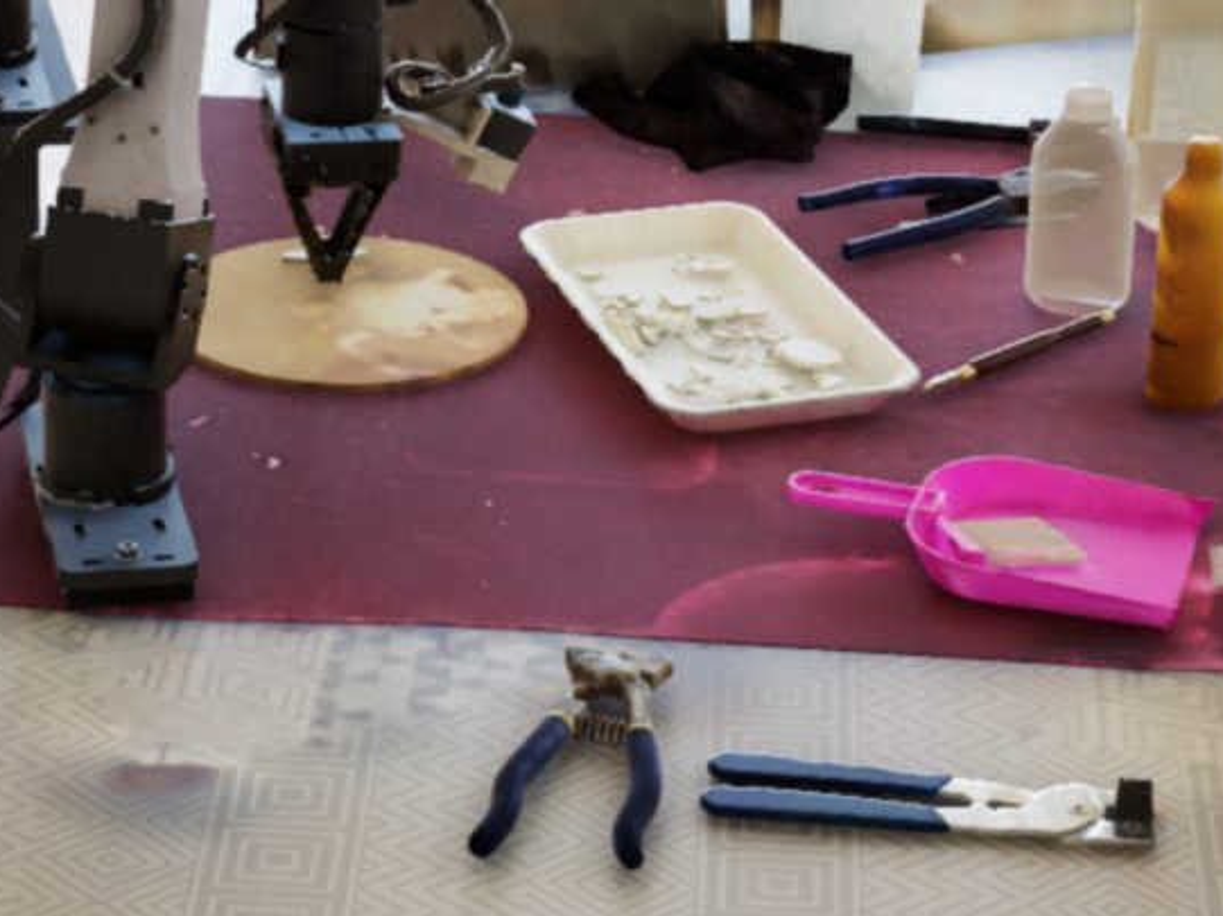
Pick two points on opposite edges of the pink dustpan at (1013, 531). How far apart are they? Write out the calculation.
Real size ≈ 20.8 cm
Edges: (789, 487), (1189, 567)
Size in the image = √((1189 - 789)² + (567 - 487)²) = 408 px
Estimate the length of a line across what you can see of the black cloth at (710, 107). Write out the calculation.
Real size ≈ 16.8 cm
Edges: (580, 107), (847, 107)
Size in the image = 847 - 580 = 267 px
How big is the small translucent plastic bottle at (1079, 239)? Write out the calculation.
Real size ≈ 11.3 cm
Edges: (1074, 316), (1087, 122)
Size in the image = √((1087 - 1074)² + (316 - 122)²) = 194 px
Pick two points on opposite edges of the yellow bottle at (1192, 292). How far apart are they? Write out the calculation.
Real size ≈ 13.1 cm
Edges: (1182, 411), (1203, 178)
Size in the image = √((1203 - 1182)² + (411 - 178)²) = 234 px
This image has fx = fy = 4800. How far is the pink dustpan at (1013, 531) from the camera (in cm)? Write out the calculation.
Depth = focal length × real size / size in the image = 4800 × 20.8 / 408 = 244.7 cm
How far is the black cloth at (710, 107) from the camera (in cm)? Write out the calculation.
Depth = focal length × real size / size in the image = 4800 × 16.8 / 267 = 302.0 cm
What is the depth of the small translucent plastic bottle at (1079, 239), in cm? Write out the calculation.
Depth = focal length × real size / size in the image = 4800 × 11.3 / 194 = 279.6 cm
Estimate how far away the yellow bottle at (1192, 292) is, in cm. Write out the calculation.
Depth = focal length × real size / size in the image = 4800 × 13.1 / 234 = 268.7 cm
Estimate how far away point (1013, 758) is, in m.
2.27
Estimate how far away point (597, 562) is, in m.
2.43
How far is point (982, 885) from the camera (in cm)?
215.8
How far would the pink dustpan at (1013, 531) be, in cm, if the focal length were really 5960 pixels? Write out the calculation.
Depth = focal length × real size / size in the image = 5960 × 20.8 / 408 = 303.8 cm
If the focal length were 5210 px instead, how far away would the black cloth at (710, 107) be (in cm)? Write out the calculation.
Depth = focal length × real size / size in the image = 5210 × 16.8 / 267 = 327.8 cm
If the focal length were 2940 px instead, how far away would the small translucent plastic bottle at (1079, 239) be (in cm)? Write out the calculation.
Depth = focal length × real size / size in the image = 2940 × 11.3 / 194 = 171.2 cm
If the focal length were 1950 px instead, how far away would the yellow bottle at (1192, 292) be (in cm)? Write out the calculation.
Depth = focal length × real size / size in the image = 1950 × 13.1 / 234 = 109.2 cm
